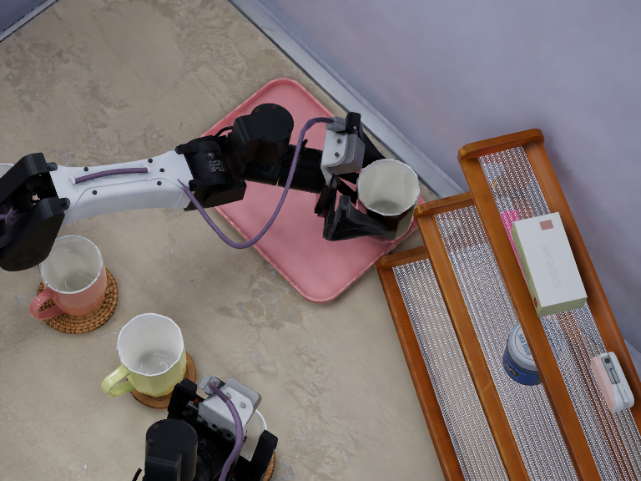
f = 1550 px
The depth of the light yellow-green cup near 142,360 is 6.6 ft.
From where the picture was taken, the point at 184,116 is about 7.2 ft away.
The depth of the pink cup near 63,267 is 6.7 ft.
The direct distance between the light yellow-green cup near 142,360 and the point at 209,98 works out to 1.4 ft.
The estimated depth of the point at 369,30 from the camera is 6.8 ft.
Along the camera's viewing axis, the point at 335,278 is 6.9 ft out.
